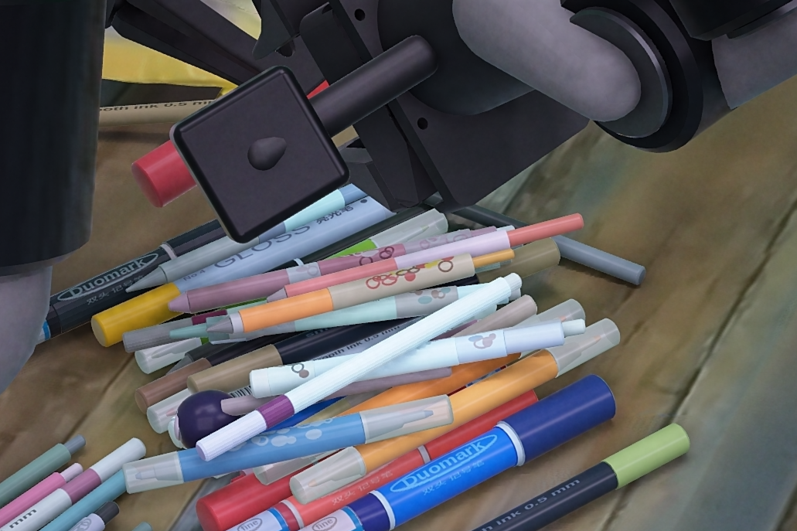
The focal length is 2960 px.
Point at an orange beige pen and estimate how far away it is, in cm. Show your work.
Location: (319, 298)
Edge pixels: (206, 330), (513, 253)
Span in the image = sqrt((513 - 206)**2 + (330 - 253)**2) = 317 px
Physical span ~ 13.0 cm
Depth = focal length * physical span / span in the image = 2960 * 13.0 / 317 = 121.4 cm
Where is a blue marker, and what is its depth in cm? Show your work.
Location: (421, 494)
Edge pixels: (439, 456), (459, 493)
Span in the image = sqrt((459 - 439)**2 + (493 - 456)**2) = 42 px
Physical span ~ 1.6 cm
Depth = focal length * physical span / span in the image = 2960 * 1.6 / 42 = 112.8 cm
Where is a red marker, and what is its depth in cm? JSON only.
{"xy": [312, 482], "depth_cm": 113.2}
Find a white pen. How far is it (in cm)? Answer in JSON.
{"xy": [418, 355], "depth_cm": 116.0}
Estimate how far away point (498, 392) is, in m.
1.166
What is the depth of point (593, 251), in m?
1.257
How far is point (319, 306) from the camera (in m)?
1.196
